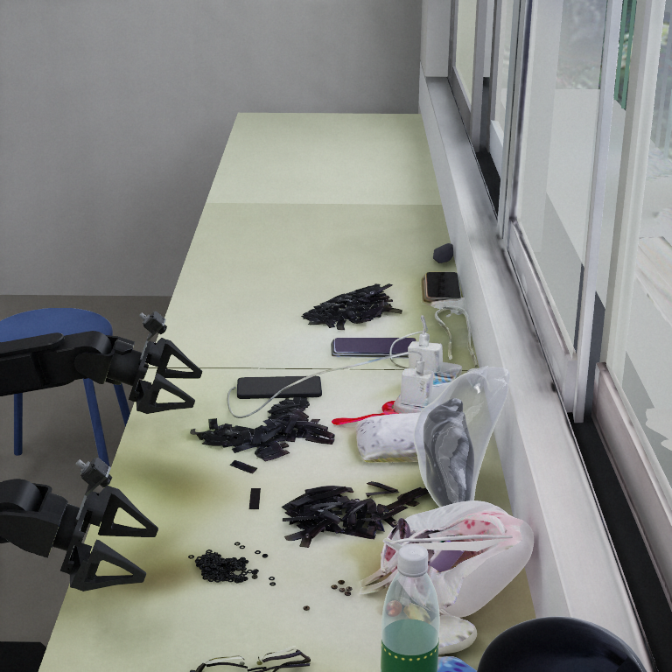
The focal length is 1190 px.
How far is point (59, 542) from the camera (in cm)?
148.8
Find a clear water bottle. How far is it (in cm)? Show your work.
Location: (399, 620)
Edges: (381, 621), (440, 623)
Apparent size = √((440 − 381)² + (623 − 621)²) = 59 px
Physical size ≈ 6.4 cm
Depth = focal length × physical size / apparent size = 1190 × 6.4 / 59 = 129.1 cm
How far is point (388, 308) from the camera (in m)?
2.43
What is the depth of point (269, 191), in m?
3.19
